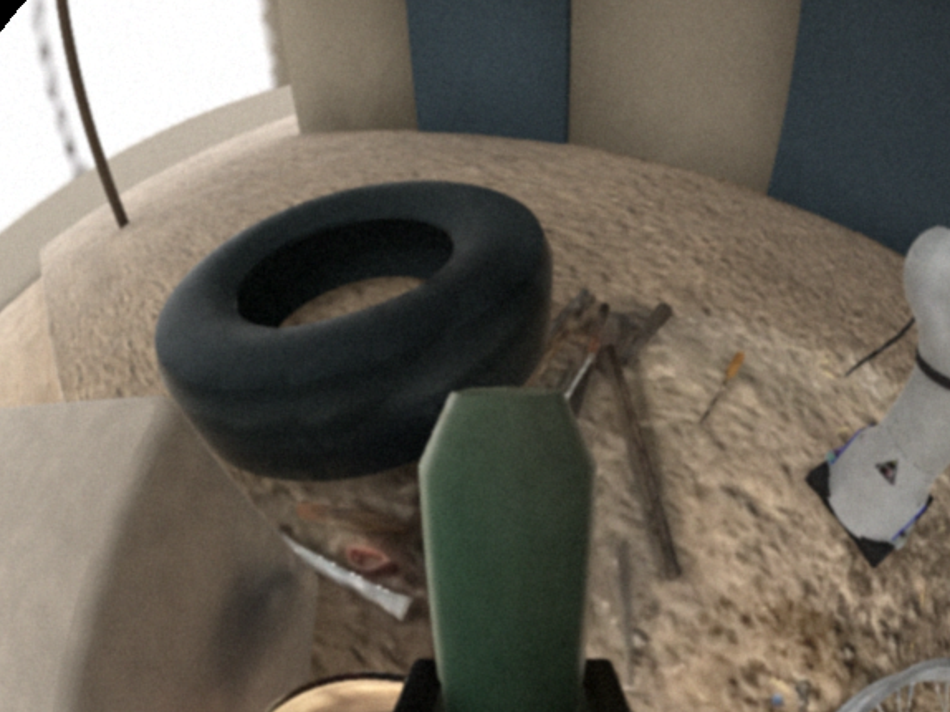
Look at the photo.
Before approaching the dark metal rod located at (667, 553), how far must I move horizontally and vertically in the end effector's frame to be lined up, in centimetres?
17.5cm to the right / 7.3cm down
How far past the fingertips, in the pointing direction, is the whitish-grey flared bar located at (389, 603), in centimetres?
about 36.0cm
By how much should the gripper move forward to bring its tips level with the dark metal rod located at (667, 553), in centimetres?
about 39.2cm
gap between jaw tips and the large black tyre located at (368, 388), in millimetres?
about 392mm
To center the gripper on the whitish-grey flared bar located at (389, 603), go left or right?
left
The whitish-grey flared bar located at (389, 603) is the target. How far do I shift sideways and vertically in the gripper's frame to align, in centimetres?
13.0cm to the left / 11.8cm down
